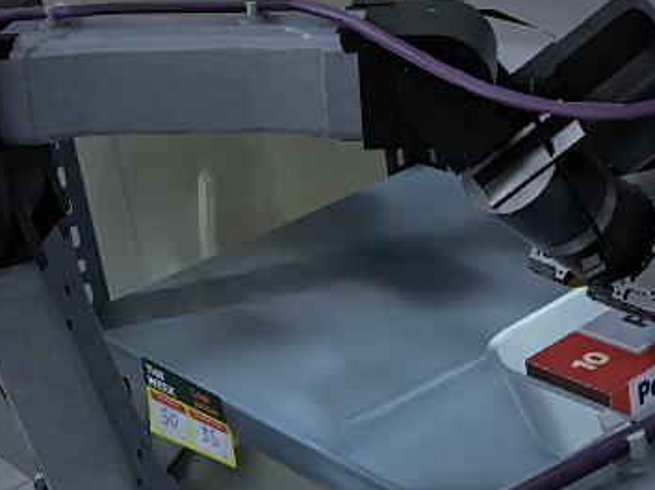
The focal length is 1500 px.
- Point (284, 60) and point (205, 299): which is further from the camera? Answer in a sentence.
- That's point (205, 299).
- What's the camera depth reading for point (368, 12)? Answer in a sentence.
- I'd say 733 millimetres.
- Give the 3D distance separating point (295, 121) and point (418, 103). Answer in a sentence.
- My estimate is 63 millimetres.
- Check whether point (52, 372) lies at a greater depth than point (418, 103).
- Yes.
- What's the depth of point (295, 121) in this frame? Tell me briefly.
- Close to 723 millimetres.
- Quick one: depth of point (570, 249)? Answer in a sentence.
- I'd say 762 millimetres.
- Tell me how far it is between point (570, 249) and point (205, 299). Tell me briefly.
- Straight line: 498 millimetres.
